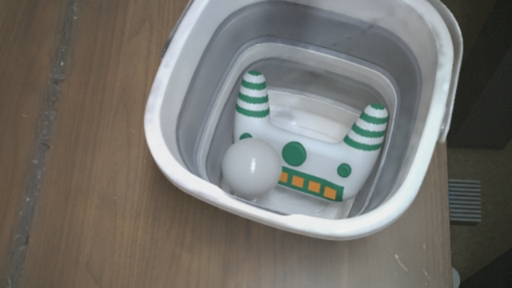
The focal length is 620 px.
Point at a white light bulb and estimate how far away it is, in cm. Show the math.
Location: (254, 176)
Edges: (235, 142), (268, 192)
Size in the image = sqrt((268 - 235)^2 + (192 - 142)^2) = 60 px
Actual size: about 5.9 cm
Distance = focal length * actual size / size in the image = 620 * 5.9 / 60 = 61.0 cm
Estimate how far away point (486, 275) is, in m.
1.251
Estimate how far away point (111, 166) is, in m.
0.710
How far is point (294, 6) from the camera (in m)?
0.595
